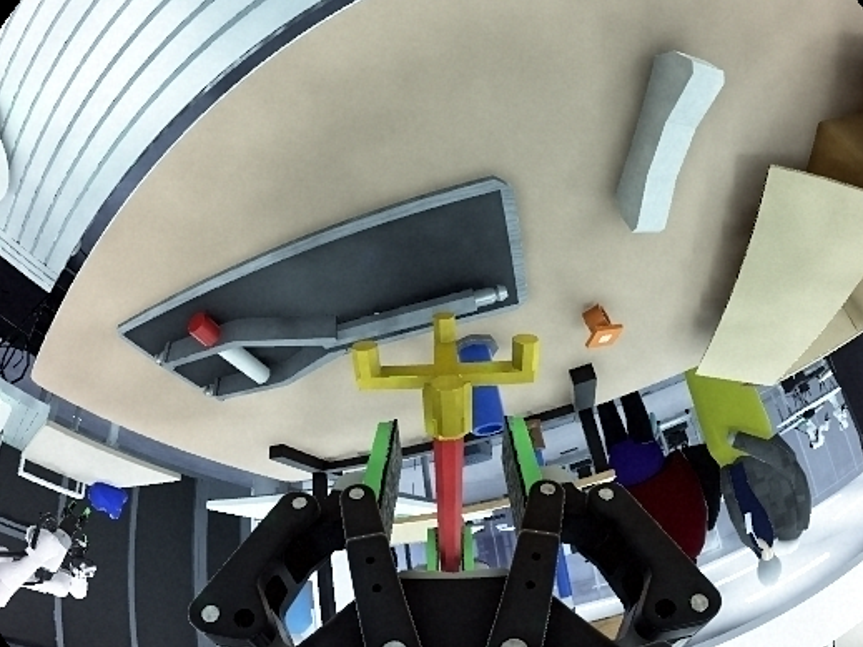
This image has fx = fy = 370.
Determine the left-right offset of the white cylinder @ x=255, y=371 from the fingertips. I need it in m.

left: 0.172

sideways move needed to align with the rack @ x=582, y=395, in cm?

right: 17.7

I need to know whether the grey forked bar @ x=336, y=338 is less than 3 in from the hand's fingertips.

no

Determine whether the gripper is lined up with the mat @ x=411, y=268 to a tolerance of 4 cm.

no

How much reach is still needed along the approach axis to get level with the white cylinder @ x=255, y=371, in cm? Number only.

13.6

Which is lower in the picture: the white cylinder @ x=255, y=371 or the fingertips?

the fingertips

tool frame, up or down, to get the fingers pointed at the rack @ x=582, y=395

down

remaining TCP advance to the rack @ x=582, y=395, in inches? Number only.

10.3

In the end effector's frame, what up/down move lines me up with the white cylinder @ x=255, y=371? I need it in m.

down: 0.041

